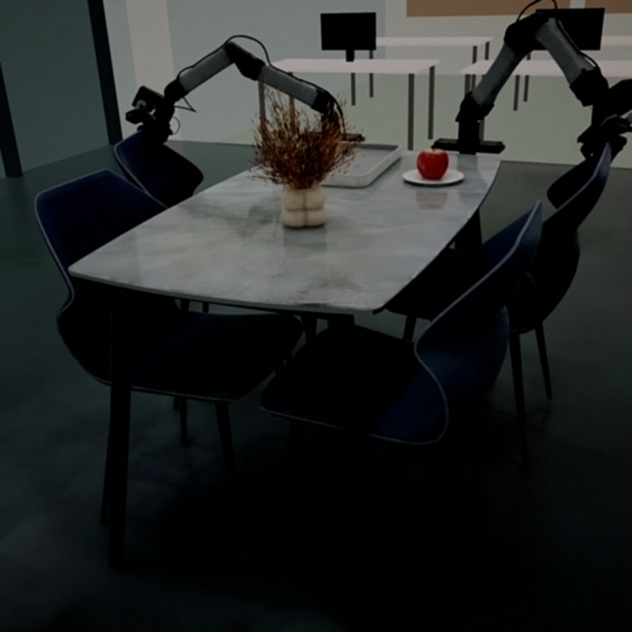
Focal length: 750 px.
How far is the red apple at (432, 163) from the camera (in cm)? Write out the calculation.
Actual size ≈ 8.3 cm
Edge pixels: (432, 148), (432, 180)
Apparent size = 180 - 148 = 32 px
Depth = focal length * actual size / apparent size = 750 * 8.3 / 32 = 194.5 cm
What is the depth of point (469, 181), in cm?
191.7
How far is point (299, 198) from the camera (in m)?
1.582
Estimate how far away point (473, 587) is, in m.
1.621
